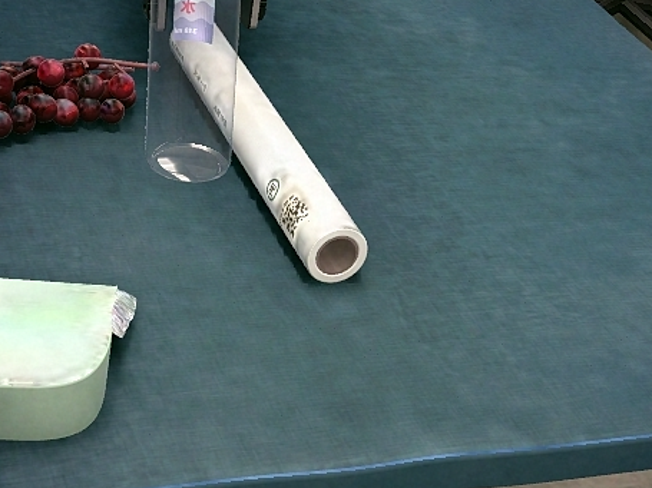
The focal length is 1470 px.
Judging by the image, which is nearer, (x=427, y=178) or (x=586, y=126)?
(x=427, y=178)

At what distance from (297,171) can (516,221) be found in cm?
16.1

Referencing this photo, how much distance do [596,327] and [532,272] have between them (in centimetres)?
6.3

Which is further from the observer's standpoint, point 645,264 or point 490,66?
point 490,66

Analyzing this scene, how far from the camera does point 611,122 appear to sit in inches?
44.45

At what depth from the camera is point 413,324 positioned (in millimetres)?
856

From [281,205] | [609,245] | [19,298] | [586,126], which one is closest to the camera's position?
[19,298]

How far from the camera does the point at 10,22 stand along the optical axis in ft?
3.719

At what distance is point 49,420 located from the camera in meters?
0.720

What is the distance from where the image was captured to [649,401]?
2.697 ft

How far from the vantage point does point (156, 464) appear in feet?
2.370

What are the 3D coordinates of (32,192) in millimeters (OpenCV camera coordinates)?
(-183, -32, 924)

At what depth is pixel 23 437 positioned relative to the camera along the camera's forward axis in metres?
0.723

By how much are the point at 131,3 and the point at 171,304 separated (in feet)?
1.404

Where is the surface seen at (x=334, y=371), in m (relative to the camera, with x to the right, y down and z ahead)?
(0.005, 0.070, 0.807)

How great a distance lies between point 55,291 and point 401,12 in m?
0.549

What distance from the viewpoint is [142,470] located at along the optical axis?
0.717 metres
